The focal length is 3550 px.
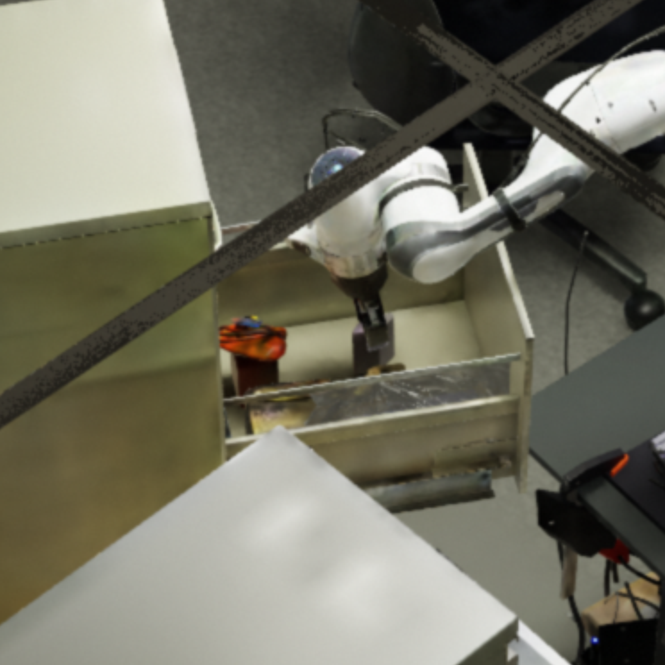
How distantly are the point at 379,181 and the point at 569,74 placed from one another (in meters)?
1.409

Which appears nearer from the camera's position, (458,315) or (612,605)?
(458,315)

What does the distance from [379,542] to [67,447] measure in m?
0.631

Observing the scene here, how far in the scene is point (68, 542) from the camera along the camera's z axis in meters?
4.485

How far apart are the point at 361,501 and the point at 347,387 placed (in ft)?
1.765

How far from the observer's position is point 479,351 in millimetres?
4752

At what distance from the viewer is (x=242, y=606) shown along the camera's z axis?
3.796 metres

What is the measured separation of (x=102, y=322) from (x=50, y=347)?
0.232 ft

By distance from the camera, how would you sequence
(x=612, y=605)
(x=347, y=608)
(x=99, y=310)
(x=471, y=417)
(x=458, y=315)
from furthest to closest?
(x=612, y=605) > (x=458, y=315) > (x=471, y=417) > (x=99, y=310) > (x=347, y=608)

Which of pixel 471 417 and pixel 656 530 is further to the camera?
pixel 656 530

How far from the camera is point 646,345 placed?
5113mm

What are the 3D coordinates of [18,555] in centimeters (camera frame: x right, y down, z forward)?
(-39.7, 28.2, 448.4)

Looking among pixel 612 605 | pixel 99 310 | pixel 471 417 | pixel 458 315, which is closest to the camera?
pixel 99 310

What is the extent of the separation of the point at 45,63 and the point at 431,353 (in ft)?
2.567

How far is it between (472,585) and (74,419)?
70.5 cm

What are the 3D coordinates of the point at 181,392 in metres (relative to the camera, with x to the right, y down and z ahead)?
(-0.184, 0.073, 4.315)

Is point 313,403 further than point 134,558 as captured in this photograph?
Yes

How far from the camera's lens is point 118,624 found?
3.783 metres

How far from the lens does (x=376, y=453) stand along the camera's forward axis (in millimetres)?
4524

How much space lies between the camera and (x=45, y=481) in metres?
4.389

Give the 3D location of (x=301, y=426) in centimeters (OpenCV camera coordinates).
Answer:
(-4.0, 12.0, 452.1)

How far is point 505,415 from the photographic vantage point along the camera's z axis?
4.518m

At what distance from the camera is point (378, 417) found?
447.0 cm
